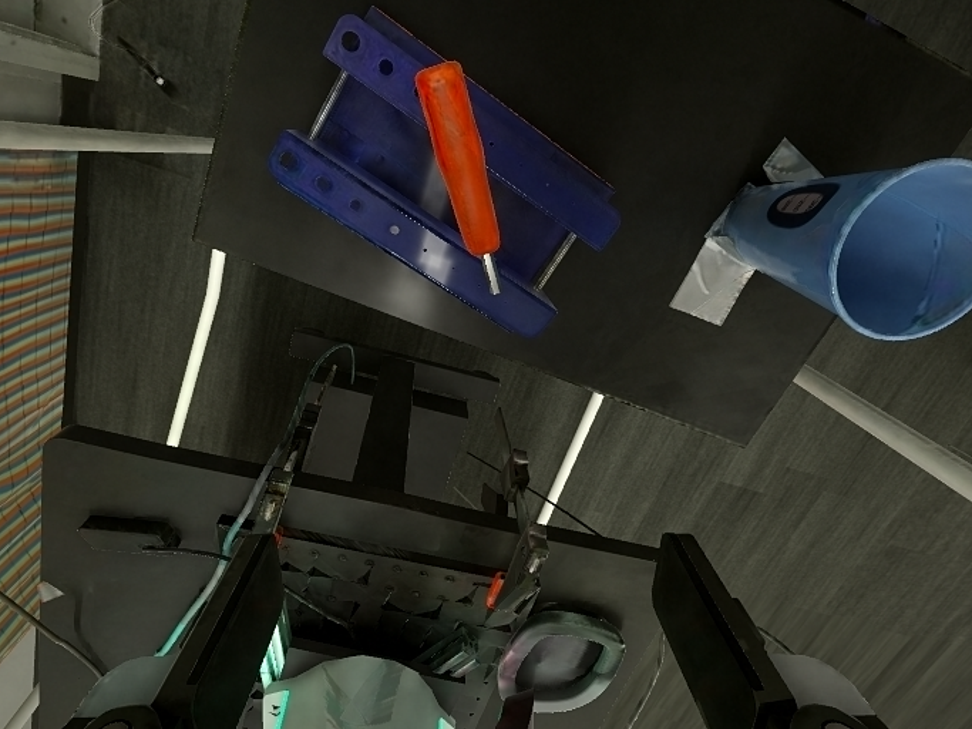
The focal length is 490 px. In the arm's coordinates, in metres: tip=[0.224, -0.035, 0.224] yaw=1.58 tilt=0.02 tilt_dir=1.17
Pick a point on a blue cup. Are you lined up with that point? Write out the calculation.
Blue cup: pixel (884, 239)
Where the gripper would land: (451, 289)
Gap right in the picture ≈ 0.269 m
Gap up in the picture ≈ 0.039 m
Picture right, in the arm's axes = (cos(yaw), sin(yaw)) = (cos(1.58), sin(1.58)) = (-0.009, 1.000)
Picture up, in the arm's axes = (-sin(yaw), cos(yaw)) = (-1.000, -0.009)
Move = gap right * picture right + gap up * picture up = 0.269 * (-0.009, 1.000) + 0.039 * (-1.000, -0.009) = (-0.041, 0.269) m
Goal = tip + move = (0.224, -0.035) + (-0.041, 0.269) = (0.183, 0.234) m
Distance to move = sqrt((-0.041)^2 + 0.269^2) = 0.272 m
Lined up (within 0.02 m)? 0.272 >= 0.02, so no
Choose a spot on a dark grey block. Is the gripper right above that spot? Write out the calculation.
Dark grey block: pixel (98, 536)
Where the gripper would land: (451, 289)
Gap right in the picture ≈ -0.304 m
Gap up in the picture ≈ -0.217 m
Picture right, in the arm's axes = (cos(yaw), sin(yaw)) = (cos(1.58), sin(1.58)) = (-0.009, 1.000)
Picture up, in the arm's axes = (-sin(yaw), cos(yaw)) = (-1.000, -0.009)
Move = gap right * picture right + gap up * picture up = -0.304 * (-0.009, 1.000) + (-0.217) * (-1.000, -0.009) = (0.220, -0.302) m
Goal = tip + move = (0.224, -0.035) + (0.220, -0.302) = (0.444, -0.337) m
Distance to move = sqrt(0.220^2 + (-0.302)^2) = 0.374 m
Lined up (within 0.02 m)? 0.374 >= 0.02, so no
